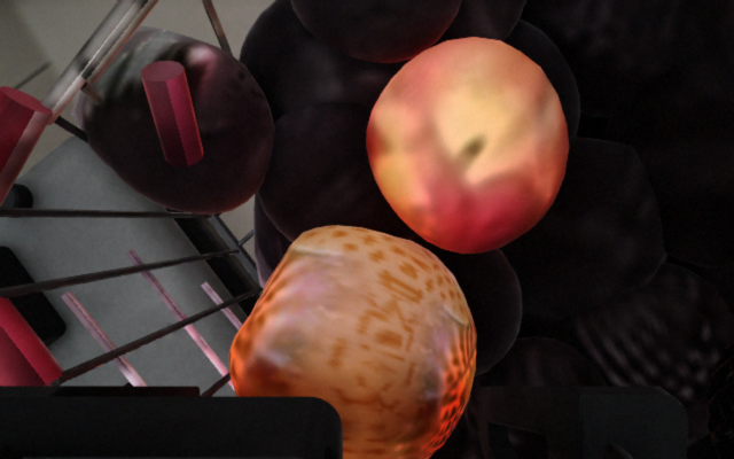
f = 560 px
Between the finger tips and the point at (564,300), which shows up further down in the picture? The finger tips are further down in the picture.
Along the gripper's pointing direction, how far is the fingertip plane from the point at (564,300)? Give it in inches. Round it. Looks like 3 inches.
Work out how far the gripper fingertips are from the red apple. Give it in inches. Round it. Around 4 inches, I'd say.
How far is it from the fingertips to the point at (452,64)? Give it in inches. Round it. Approximately 5 inches.
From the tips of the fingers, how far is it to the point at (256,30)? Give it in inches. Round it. 6 inches in a straight line.
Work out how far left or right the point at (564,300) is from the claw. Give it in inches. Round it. Should be 4 inches right.
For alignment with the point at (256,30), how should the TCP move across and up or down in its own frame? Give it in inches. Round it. Move 2 inches left and 5 inches up.
